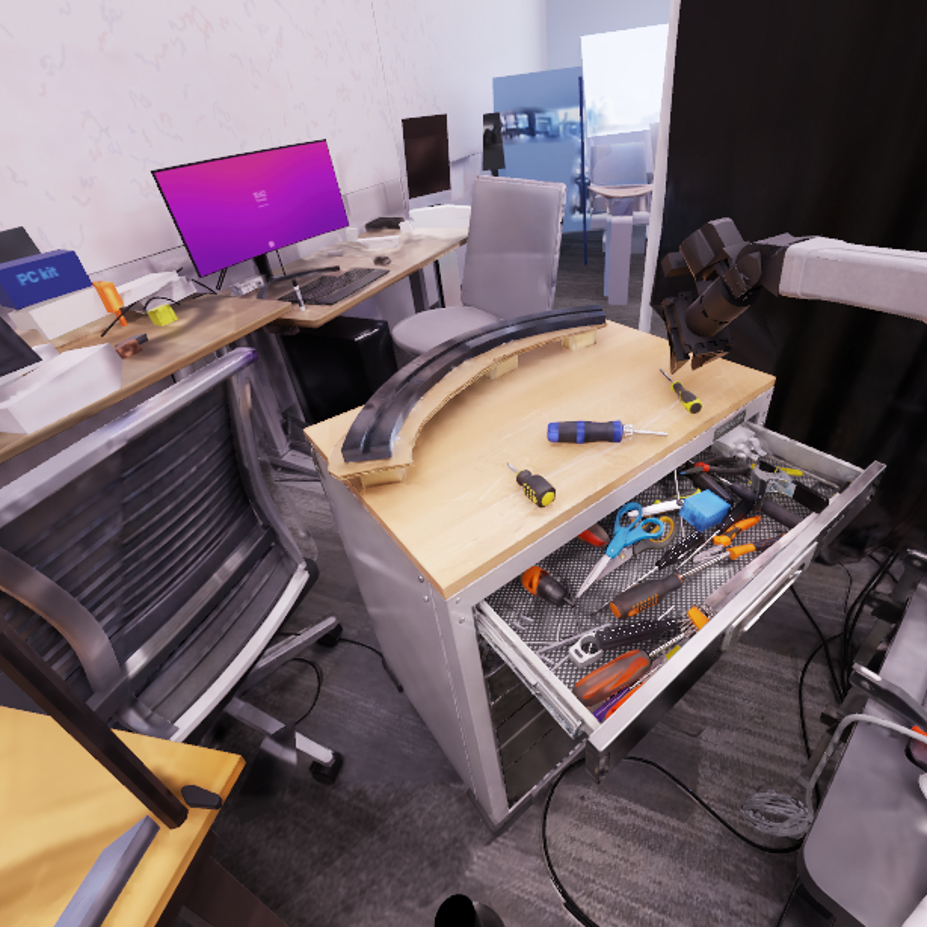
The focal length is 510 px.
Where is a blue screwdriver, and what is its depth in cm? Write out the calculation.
Location: (583, 429)
Edge pixels: (546, 431), (667, 431)
Size in the image = 667 - 546 = 121 px
Real size ≈ 18.3 cm
Distance from the camera = focal length × real size / size in the image = 510 × 18.3 / 121 = 77.1 cm
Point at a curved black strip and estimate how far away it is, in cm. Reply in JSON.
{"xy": [379, 429], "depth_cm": 73.1}
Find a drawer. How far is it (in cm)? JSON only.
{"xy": [736, 618], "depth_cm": 60.2}
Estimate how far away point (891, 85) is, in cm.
106.8
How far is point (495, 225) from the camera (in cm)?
214.2
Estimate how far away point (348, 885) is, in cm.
106.8
